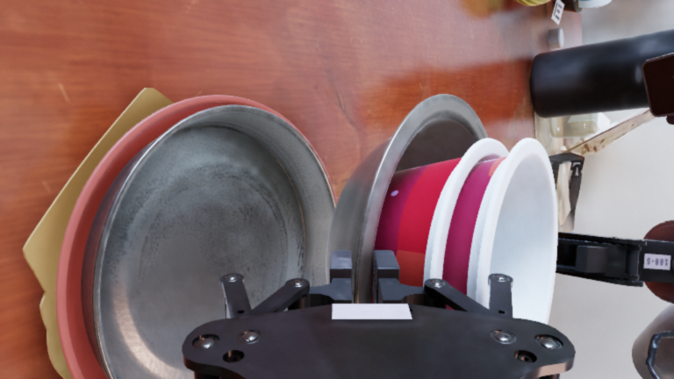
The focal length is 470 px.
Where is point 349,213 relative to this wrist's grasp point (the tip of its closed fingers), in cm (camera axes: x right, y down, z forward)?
(-0.4, -2.1, 1.1)

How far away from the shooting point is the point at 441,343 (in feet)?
0.36

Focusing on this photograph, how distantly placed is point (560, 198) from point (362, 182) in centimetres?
76.5

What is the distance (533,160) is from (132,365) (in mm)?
186

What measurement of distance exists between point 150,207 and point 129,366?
6.0 centimetres

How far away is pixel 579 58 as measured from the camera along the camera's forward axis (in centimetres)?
65.4

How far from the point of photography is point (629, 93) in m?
0.62

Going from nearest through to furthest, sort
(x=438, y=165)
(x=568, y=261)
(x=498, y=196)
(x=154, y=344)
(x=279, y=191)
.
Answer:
1. (x=498, y=196)
2. (x=154, y=344)
3. (x=438, y=165)
4. (x=279, y=191)
5. (x=568, y=261)

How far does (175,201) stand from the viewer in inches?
7.62

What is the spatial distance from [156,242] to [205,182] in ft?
0.11

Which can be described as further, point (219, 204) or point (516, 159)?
point (219, 204)

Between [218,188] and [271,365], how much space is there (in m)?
0.12

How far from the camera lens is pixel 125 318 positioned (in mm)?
176

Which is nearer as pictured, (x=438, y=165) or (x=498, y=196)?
(x=498, y=196)

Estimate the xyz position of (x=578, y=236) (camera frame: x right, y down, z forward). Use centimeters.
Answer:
(14.2, 2.8, 27.7)

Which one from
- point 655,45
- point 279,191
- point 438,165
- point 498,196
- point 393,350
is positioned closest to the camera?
point 393,350

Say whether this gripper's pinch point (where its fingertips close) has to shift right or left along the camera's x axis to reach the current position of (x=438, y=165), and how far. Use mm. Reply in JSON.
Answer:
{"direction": "right", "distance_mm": 35}

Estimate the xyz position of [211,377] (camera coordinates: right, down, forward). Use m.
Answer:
(-0.029, 0.044, 0.109)

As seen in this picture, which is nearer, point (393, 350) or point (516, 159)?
point (393, 350)

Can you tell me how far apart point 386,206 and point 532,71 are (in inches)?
23.02

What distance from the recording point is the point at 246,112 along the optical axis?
0.20m

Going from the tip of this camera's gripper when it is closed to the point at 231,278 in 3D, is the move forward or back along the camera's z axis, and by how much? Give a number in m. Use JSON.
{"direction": "back", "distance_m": 0.028}

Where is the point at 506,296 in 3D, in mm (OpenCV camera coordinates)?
(50, 32, 139)

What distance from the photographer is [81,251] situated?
0.17 meters

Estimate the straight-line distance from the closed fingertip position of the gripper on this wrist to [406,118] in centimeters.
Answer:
6.2

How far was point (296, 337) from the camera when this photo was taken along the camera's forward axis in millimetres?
111

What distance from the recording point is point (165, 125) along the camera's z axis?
19.3cm
